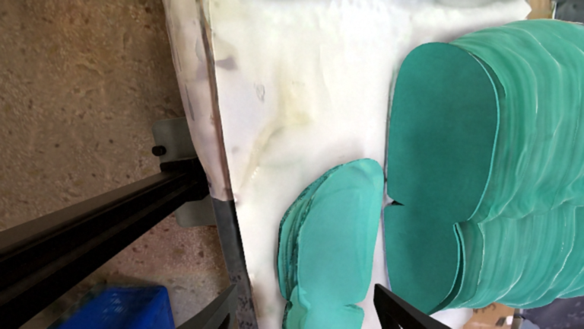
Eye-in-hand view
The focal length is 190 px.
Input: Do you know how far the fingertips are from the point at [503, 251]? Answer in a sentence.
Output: The gap between the jaw tips and the point at [503, 251] is about 16.3 centimeters.
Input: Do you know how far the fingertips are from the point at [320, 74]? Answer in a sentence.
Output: From the fingertips, the distance to the point at [320, 74] comes to 16.4 centimeters.
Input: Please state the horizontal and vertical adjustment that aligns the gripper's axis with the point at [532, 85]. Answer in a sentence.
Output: In the plane at right angles to the fingers, the tool must move to align with the point at [532, 85] by 14.3 centimeters to the right and 12.9 centimeters up.
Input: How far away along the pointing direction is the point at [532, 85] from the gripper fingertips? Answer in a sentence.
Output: In the gripper's forward direction, the gap from the tips to the point at [532, 85] measures 2.0 centimeters.
